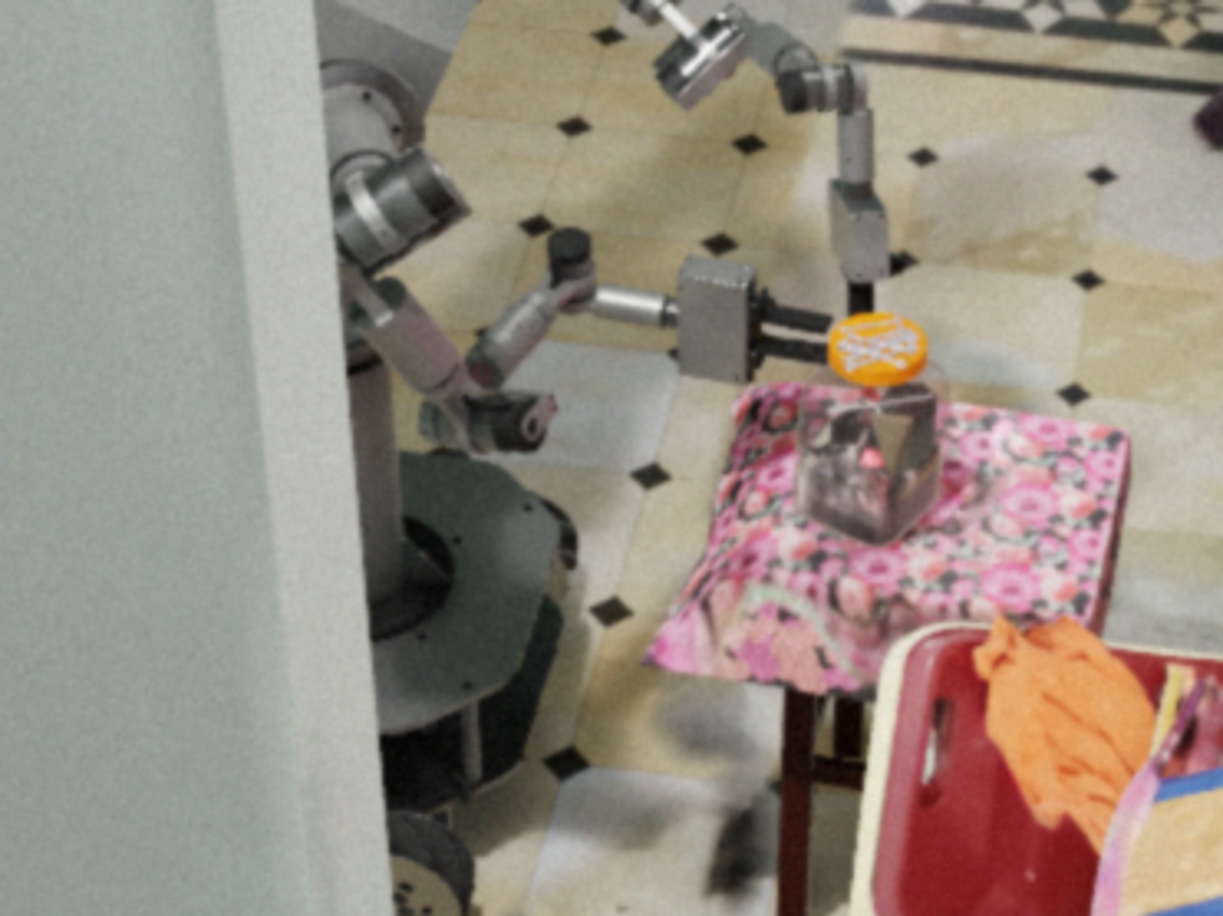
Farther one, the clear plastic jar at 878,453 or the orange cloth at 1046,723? The clear plastic jar is more distant.
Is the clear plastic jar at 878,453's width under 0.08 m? No
